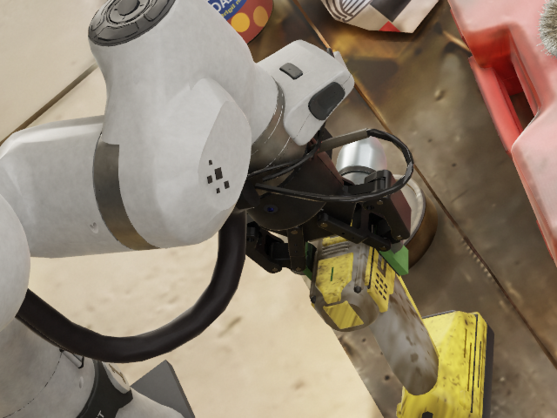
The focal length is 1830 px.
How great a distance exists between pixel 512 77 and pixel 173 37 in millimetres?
615

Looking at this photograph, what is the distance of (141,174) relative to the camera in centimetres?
119.5

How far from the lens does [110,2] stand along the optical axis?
1253 mm

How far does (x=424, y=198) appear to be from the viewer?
173.8cm

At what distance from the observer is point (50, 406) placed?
5.305ft

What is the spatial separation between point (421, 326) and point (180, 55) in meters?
0.398

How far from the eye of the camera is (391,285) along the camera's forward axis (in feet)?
4.799

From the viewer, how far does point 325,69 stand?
1333 mm

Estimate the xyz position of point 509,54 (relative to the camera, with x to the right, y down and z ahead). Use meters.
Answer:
(0.219, -0.146, 1.731)

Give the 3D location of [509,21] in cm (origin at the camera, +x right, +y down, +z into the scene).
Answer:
(21.8, -17.7, 172.8)

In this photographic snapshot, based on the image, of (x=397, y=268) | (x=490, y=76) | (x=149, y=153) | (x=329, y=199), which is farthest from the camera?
(x=490, y=76)

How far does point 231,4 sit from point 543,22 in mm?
471

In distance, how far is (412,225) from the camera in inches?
67.85

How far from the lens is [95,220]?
122.4 cm

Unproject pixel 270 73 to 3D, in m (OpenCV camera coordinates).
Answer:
(-0.006, -0.100, 1.346)

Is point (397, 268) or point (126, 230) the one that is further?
point (397, 268)

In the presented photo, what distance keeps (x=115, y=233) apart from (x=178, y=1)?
0.529 ft

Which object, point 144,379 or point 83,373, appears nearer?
point 83,373

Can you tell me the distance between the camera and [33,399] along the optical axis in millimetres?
1603

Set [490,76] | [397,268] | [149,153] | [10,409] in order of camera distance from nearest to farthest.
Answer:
1. [149,153]
2. [397,268]
3. [10,409]
4. [490,76]

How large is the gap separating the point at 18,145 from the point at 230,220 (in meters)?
0.174

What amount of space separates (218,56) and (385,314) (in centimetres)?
32.2

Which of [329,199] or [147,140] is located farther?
[329,199]
